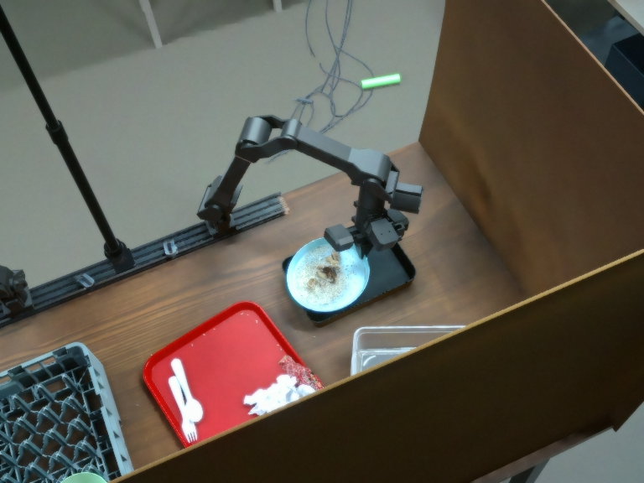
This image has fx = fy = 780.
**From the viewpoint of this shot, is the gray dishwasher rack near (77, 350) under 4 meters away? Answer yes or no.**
Yes.

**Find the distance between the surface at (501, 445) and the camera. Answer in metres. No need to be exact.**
1.4 meters.

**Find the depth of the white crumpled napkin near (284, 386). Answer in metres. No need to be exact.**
1.7 meters.

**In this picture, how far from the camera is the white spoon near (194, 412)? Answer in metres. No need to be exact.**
1.7 meters.

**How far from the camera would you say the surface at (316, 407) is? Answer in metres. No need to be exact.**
0.9 meters.

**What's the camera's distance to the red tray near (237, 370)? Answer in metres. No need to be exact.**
1.7 meters.

